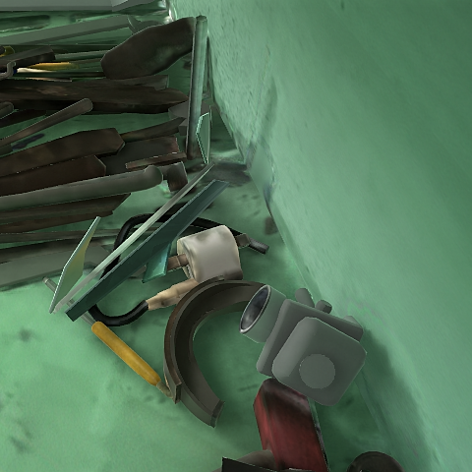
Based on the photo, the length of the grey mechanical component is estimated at 8.7 cm.
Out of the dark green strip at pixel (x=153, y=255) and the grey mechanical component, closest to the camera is the grey mechanical component.
